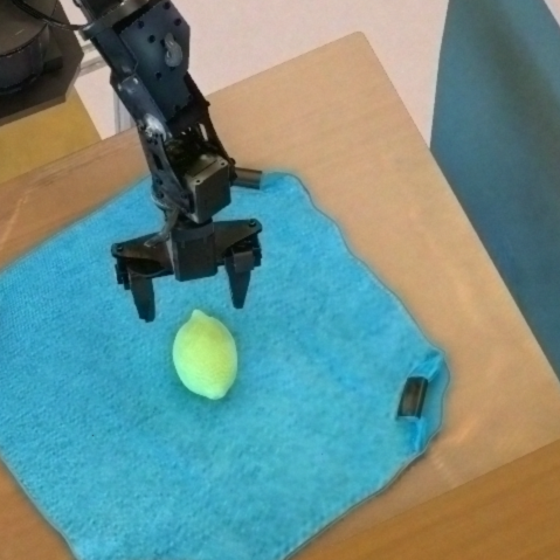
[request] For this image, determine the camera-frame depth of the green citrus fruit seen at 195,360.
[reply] 6.1 ft
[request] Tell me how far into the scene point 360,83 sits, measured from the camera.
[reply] 6.5 ft
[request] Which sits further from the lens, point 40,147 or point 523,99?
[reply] Point 40,147
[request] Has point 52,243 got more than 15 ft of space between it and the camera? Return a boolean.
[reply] False
